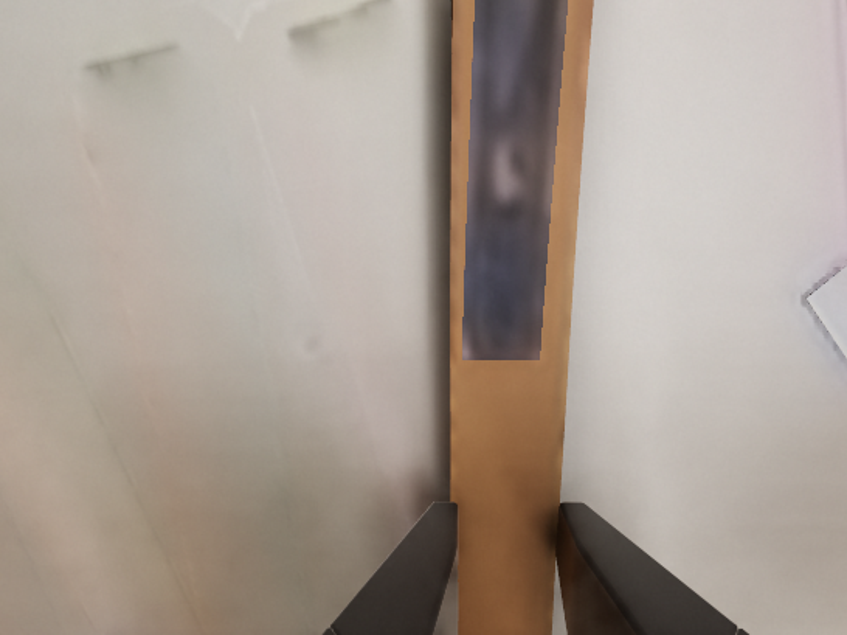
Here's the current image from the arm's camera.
Q: Tell me how the hand must move, in its own frame, to be at the small white rectangle at (838, 308). [centimeters]
A: right: 5.3, then up: 3.1, then forward: 1.3
